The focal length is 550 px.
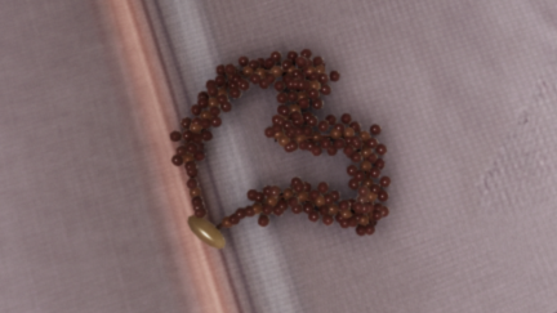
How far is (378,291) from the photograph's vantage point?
117 millimetres

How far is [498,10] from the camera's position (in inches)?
5.16

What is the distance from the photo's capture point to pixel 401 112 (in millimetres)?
126

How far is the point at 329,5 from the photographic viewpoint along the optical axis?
13.1 centimetres

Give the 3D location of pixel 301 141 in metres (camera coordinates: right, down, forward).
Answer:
(0.005, -0.003, 0.121)

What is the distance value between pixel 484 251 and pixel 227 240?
0.184ft

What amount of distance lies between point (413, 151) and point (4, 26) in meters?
0.095

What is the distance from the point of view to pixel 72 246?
0.384ft

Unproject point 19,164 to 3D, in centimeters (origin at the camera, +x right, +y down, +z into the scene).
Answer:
(-5.4, 0.2, 12.1)

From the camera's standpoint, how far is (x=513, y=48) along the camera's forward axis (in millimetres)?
129

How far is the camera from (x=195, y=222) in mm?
116

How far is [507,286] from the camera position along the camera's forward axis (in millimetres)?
117

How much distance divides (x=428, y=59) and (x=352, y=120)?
0.024 metres

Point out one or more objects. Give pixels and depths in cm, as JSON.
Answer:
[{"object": "dark red bead necklace", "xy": [185, 156], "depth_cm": 12.0}]
